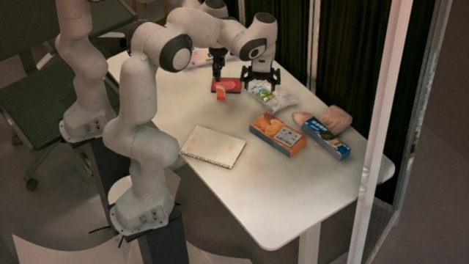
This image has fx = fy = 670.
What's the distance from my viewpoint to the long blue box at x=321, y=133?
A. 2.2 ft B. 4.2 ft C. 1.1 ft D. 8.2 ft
D
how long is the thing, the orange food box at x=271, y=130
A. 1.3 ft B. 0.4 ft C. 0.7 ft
C
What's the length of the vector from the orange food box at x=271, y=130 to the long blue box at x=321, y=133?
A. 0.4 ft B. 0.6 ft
B
